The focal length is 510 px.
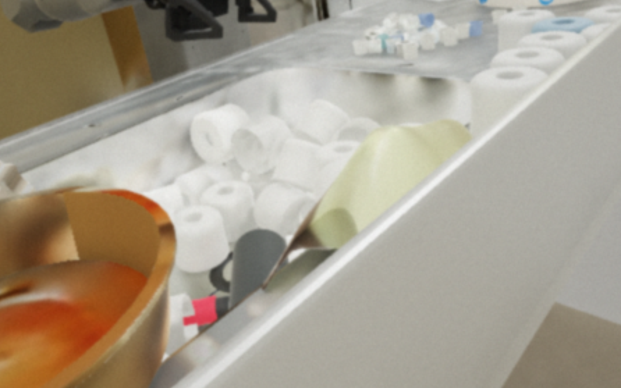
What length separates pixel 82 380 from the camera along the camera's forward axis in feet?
0.595

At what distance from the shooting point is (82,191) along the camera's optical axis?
31.3cm

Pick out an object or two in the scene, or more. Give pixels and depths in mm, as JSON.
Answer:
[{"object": "white cap", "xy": [268, 136], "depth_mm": 565}]

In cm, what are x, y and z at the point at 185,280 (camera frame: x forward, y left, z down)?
(51.7, 12.6, 8.7)

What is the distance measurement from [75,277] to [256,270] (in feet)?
0.494

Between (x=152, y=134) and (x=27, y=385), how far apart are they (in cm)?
38.4

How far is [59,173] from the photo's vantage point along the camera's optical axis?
514 mm

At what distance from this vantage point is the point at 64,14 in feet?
2.831

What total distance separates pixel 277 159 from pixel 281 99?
0.159 m

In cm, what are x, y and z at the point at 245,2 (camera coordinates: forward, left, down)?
(68.0, 8.8, -26.1)

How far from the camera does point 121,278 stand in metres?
0.306

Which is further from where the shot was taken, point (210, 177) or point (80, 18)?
point (80, 18)

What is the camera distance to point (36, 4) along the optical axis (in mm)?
906

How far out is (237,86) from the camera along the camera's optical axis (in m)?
0.667

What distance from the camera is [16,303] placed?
0.976 feet

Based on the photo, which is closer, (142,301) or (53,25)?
(142,301)

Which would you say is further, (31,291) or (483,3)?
(483,3)

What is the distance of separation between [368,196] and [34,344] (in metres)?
0.190
